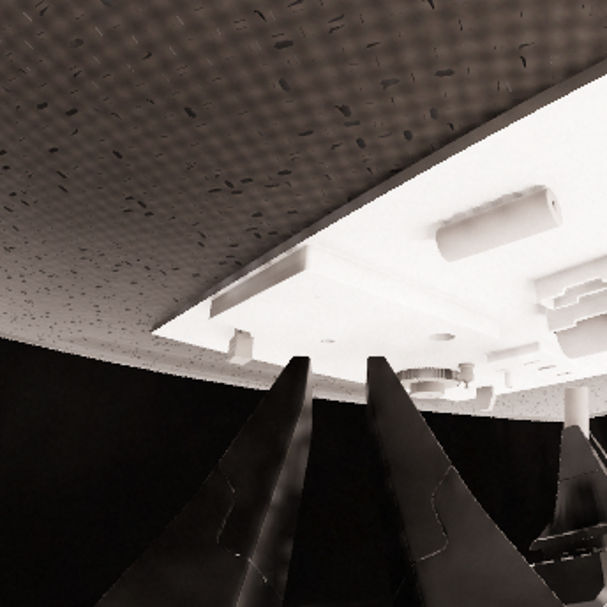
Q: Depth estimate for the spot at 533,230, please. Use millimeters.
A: 164mm
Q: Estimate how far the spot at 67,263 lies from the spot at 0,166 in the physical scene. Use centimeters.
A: 10.5cm
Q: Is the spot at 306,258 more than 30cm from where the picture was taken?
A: No
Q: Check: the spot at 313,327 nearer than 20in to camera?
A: Yes
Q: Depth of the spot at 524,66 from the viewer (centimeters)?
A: 11.9cm
